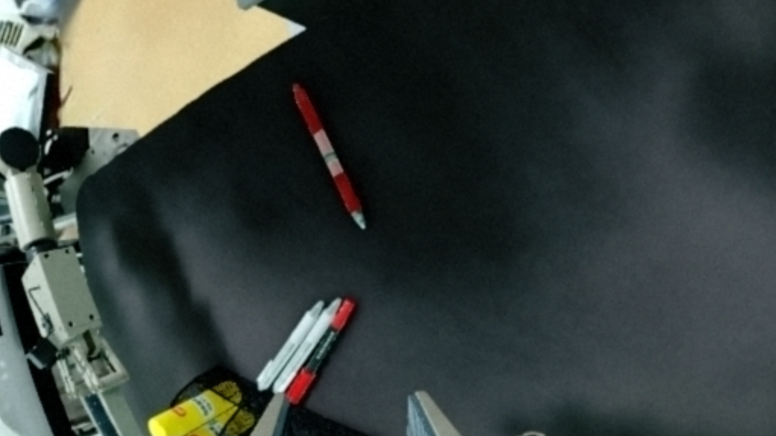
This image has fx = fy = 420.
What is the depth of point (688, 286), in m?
0.23
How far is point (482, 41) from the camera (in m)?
0.30
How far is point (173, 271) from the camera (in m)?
0.50
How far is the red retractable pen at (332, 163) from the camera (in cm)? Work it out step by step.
True size ≈ 14.4 cm
Endpoints: (294, 85), (364, 227)
Size in pixels = √((364 − 294)² + (227 − 85)²) = 158 px
Depth = focal length × true size / size in pixels = 420 × 14.4 / 158 = 38.3 cm
